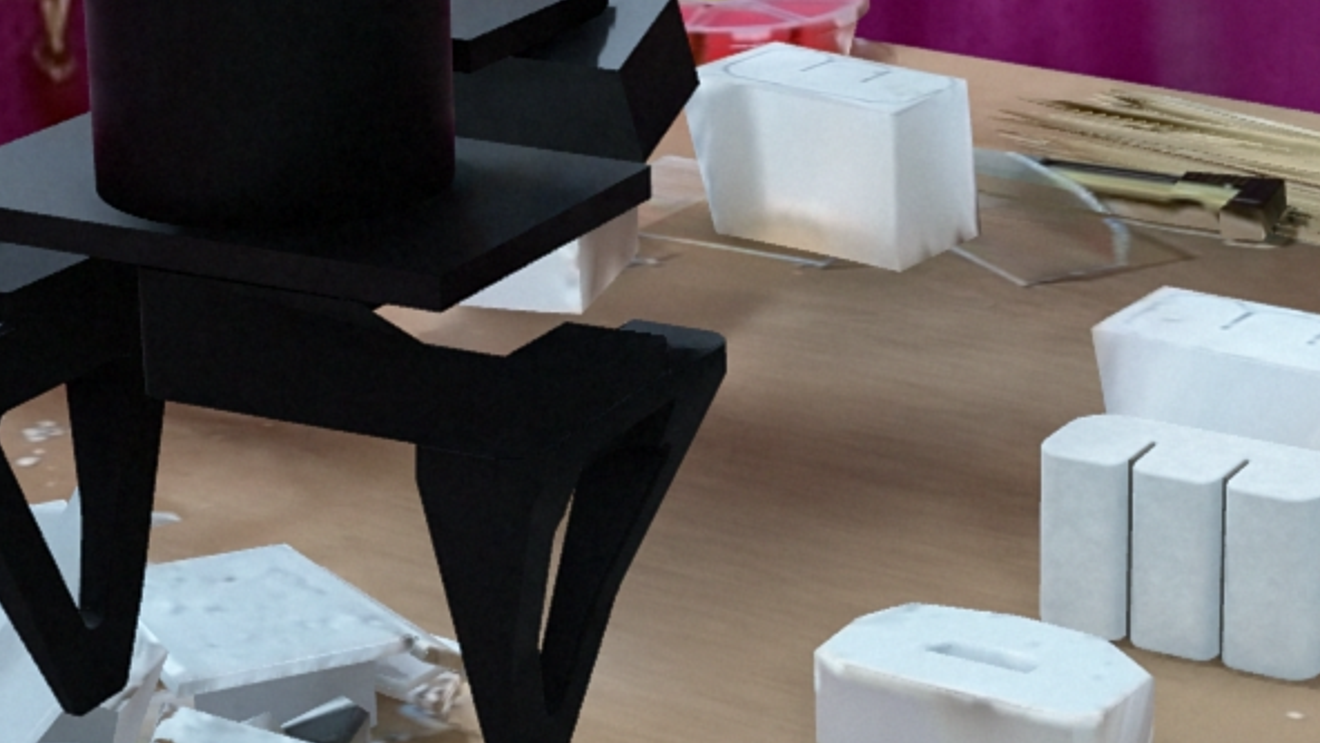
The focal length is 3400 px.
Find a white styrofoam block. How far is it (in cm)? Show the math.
Position in the image: (1111, 498)
Opposite edges: (1172, 653), (1213, 433)
Size in the image = sqrt((1213 - 1172)**2 + (653 - 433)**2) = 224 px
True size ~ 5.1 cm
Depth = focal length * true size / size in the image = 3400 * 5.1 / 224 = 77.4 cm
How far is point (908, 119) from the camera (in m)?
1.017
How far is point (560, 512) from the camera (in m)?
0.529
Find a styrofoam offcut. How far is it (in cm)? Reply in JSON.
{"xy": [186, 605], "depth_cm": 71.2}
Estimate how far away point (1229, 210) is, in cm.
106.0
